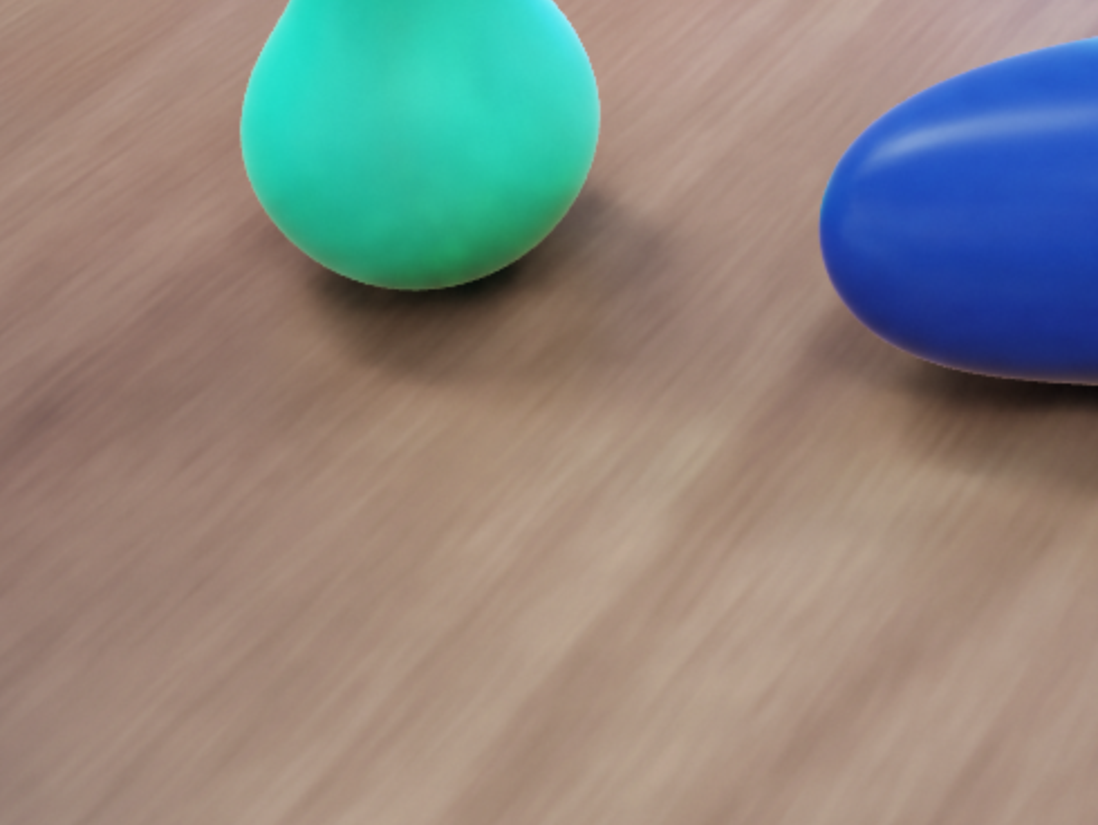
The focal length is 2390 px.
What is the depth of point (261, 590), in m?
0.24
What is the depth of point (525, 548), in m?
0.24
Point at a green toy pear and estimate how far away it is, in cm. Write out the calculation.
Location: (388, 128)
Opposite edges: (287, 5), (600, 106)
Apparent size = √((600 − 287)² + (106 − 5)²) = 329 px
True size ≈ 3.7 cm
Distance = focal length × true size ÷ apparent size = 2390 × 3.7 ÷ 329 = 26.9 cm
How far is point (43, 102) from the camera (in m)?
0.33
